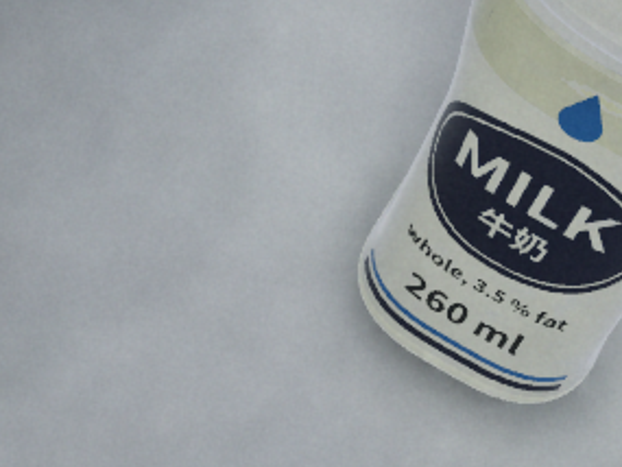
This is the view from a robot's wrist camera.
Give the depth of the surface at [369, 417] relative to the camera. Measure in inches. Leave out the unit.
11
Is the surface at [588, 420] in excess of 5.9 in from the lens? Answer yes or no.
yes
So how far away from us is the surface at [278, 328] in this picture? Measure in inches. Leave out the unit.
11
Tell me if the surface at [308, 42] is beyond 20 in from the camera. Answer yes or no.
no
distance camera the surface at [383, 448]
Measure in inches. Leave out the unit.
11
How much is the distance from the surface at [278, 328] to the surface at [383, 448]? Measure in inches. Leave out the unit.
1
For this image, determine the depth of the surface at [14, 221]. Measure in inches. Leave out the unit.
11
